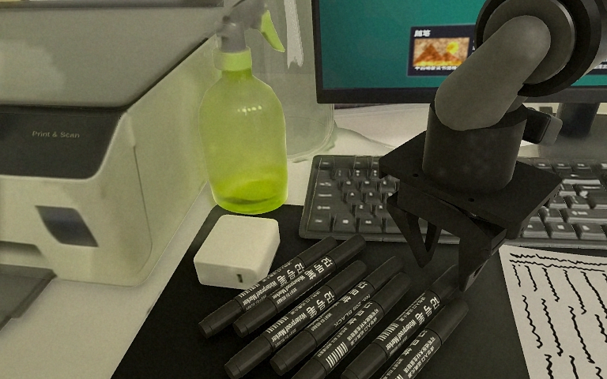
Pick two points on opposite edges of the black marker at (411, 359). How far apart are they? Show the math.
True size ≈ 1.5 cm
Edge pixels: (403, 352), (421, 368)
Size in the image = sqrt((421 - 403)^2 + (368 - 352)^2) = 24 px
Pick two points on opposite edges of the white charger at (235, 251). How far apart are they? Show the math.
True size ≈ 6.5 cm
Edge pixels: (200, 247), (275, 256)
Size in the image = sqrt((275 - 200)^2 + (256 - 247)^2) = 76 px
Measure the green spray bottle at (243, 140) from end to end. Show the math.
True size ≈ 13.8 cm
Edge pixels: (234, 71), (253, 214)
Size in the image = sqrt((253 - 234)^2 + (214 - 71)^2) = 144 px
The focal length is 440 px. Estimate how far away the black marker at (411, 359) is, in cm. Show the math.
Depth = focal length * true size / size in the image = 440 * 1.5 / 24 = 27.5 cm
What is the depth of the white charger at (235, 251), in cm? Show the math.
Depth = focal length * true size / size in the image = 440 * 6.5 / 76 = 37.6 cm
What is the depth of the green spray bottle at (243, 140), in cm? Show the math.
Depth = focal length * true size / size in the image = 440 * 13.8 / 144 = 42.2 cm
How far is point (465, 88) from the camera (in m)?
0.228
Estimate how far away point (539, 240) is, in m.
0.379
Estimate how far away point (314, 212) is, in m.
0.413
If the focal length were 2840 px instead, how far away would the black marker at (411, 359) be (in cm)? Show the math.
Depth = focal length * true size / size in the image = 2840 * 1.5 / 24 = 177.5 cm
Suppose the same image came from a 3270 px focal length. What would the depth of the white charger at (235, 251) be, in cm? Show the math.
Depth = focal length * true size / size in the image = 3270 * 6.5 / 76 = 279.7 cm
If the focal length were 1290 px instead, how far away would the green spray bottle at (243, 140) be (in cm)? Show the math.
Depth = focal length * true size / size in the image = 1290 * 13.8 / 144 = 123.6 cm
